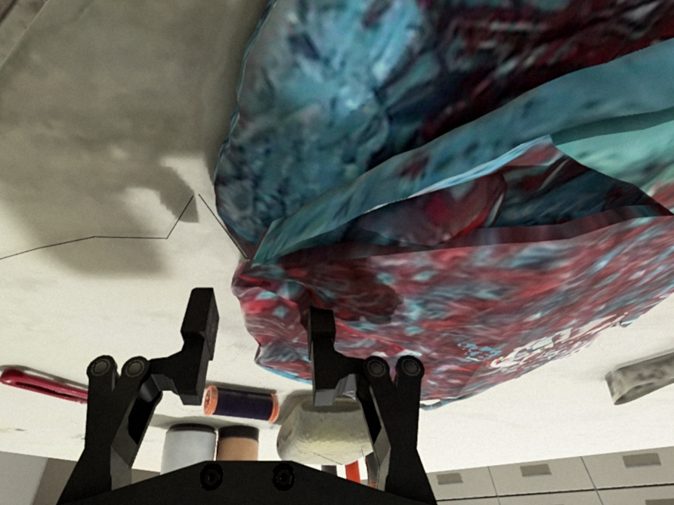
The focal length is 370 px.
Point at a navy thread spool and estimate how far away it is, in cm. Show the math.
Location: (229, 404)
Opposite edges: (204, 399), (279, 407)
Size in the image = sqrt((279 - 204)^2 + (407 - 399)^2) = 75 px
Real size ≈ 6.0 cm
Depth = focal length * real size / size in the image = 370 * 6.0 / 75 = 29.6 cm
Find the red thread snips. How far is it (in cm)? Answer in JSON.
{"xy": [15, 379], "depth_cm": 25.3}
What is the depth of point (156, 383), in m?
0.110
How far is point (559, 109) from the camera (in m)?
0.064
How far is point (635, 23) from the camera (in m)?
0.084
